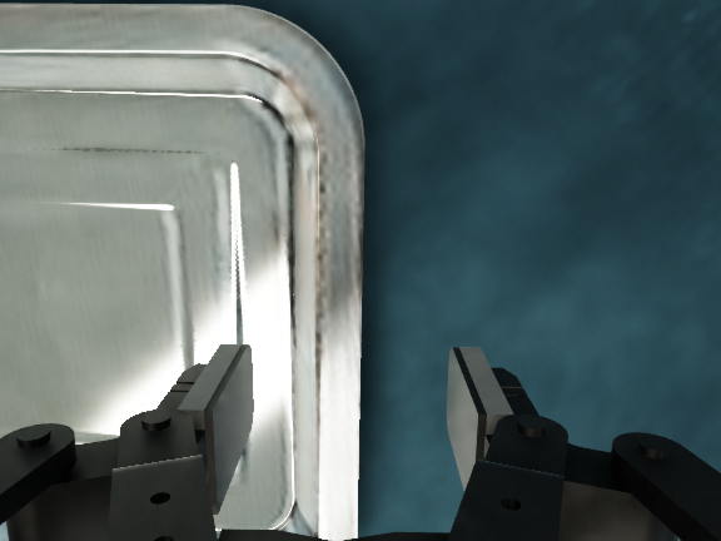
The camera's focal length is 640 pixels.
**Question:** Which sits in front relative to the camera, point (591, 507) or point (274, 487)?
**Answer:** point (591, 507)

**Question:** How far do you reckon point (21, 323) is from point (292, 521)? (in metres)
**Answer:** ~0.107 metres

**Question:** camera to point (471, 516) distance pls
(in metres)
**Answer:** ~0.078 metres

**Question:** Can you tell how far point (502, 70) is from the camera? (in metres)
**Answer:** ~0.170 metres

**Question:** Range to point (194, 49)? (in metres)
**Answer:** ~0.159 metres

**Question:** Point (21, 323) — depth? (in metres)
**Answer:** ~0.201 metres

**Question:** Can you estimate how far point (194, 49) is from point (471, 516)? (in metres)
**Answer:** ~0.131 metres

